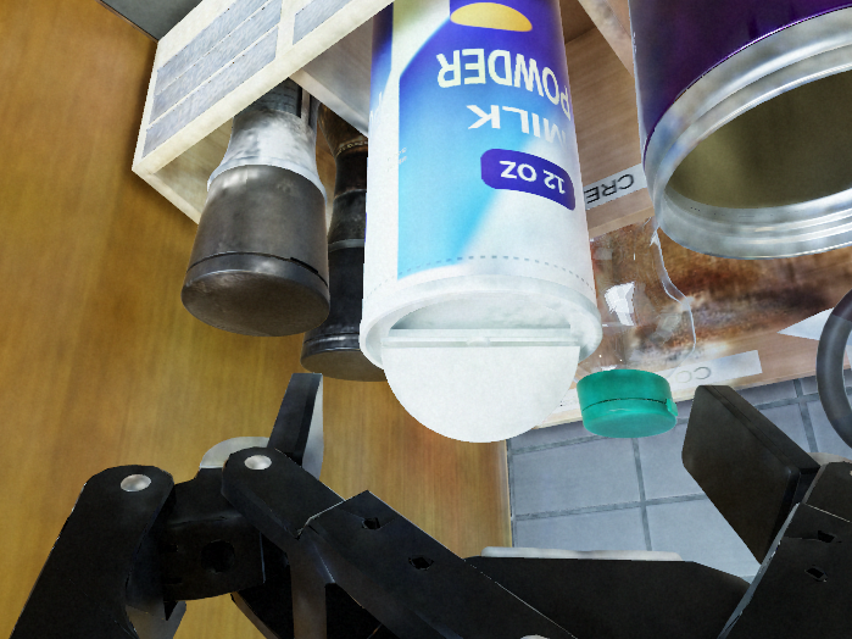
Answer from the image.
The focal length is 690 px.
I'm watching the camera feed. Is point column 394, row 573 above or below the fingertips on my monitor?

In the frame, point column 394, row 573 is below the fingertips.

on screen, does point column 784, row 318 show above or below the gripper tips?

Point column 784, row 318 appears above the gripper tips in the 2D image.

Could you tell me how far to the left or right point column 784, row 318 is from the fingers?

19 centimetres to the right, approximately.

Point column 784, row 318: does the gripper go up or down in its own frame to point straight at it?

Move down.

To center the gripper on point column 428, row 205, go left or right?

left

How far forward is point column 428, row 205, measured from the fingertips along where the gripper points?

Point column 428, row 205 is 5 centimetres ahead.

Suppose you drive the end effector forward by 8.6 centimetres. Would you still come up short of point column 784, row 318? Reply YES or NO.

YES.

